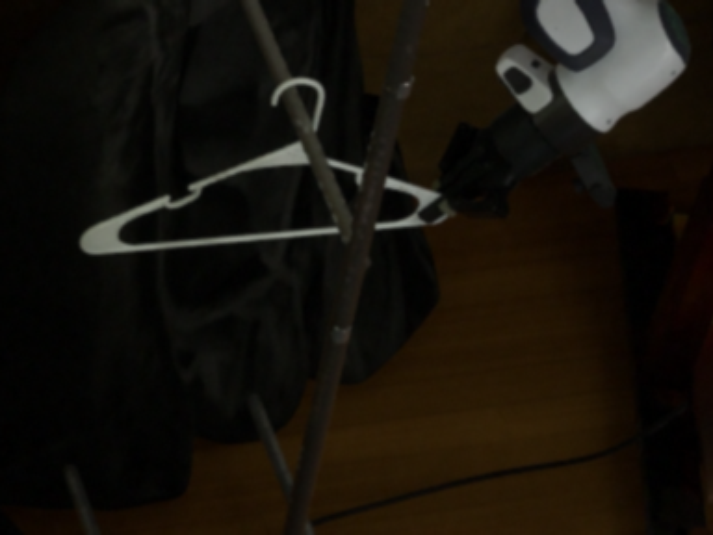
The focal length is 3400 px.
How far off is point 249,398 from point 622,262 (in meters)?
0.61

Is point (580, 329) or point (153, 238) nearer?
point (153, 238)

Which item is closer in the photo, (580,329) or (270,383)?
(270,383)

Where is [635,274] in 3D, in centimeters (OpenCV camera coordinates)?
(37.1, 0.9, 451.7)

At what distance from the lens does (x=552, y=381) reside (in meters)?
4.46

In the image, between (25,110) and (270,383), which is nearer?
(25,110)

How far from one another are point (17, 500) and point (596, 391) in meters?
0.81

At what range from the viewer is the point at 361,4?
424.7 cm

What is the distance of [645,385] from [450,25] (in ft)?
1.74

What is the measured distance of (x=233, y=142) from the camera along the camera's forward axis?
4.02 m

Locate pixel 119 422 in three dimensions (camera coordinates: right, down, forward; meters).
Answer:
(-0.284, 0.186, 4.073)

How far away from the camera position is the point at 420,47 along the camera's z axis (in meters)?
4.35

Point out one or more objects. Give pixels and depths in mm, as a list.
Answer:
- white coat hanger [93, 238]: 3563 mm
- metal clothes rack [403, 58]: 3150 mm

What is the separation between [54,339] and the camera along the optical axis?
4.01m

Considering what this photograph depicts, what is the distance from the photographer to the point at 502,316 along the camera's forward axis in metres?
4.53

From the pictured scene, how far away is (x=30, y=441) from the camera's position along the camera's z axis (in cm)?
410.1

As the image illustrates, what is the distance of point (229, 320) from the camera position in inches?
163.80

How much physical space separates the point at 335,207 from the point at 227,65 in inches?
23.23
